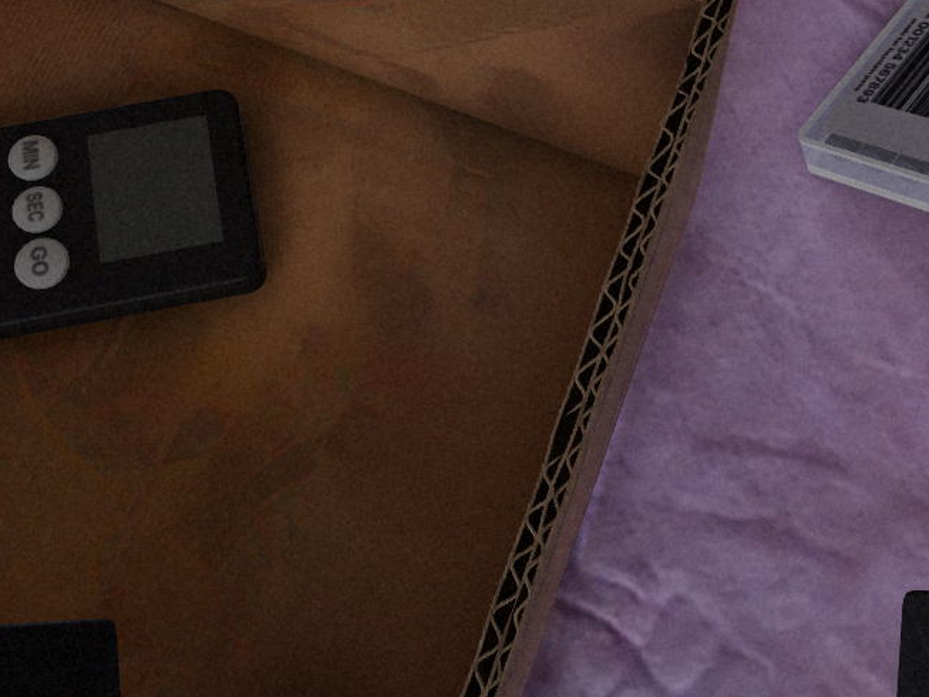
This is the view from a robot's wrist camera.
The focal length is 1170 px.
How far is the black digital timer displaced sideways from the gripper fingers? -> 3.3 inches to the left.
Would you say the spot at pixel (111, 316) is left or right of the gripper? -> Left.
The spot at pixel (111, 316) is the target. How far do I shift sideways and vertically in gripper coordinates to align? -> 3.3 inches to the left, then 0.8 inches up.
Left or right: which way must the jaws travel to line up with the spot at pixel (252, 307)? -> Left.
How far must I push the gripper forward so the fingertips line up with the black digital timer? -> Approximately 5.1 inches.
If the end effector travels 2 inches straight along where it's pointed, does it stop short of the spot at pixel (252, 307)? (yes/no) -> Yes.
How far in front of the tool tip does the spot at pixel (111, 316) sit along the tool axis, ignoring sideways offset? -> Approximately 4.8 inches.
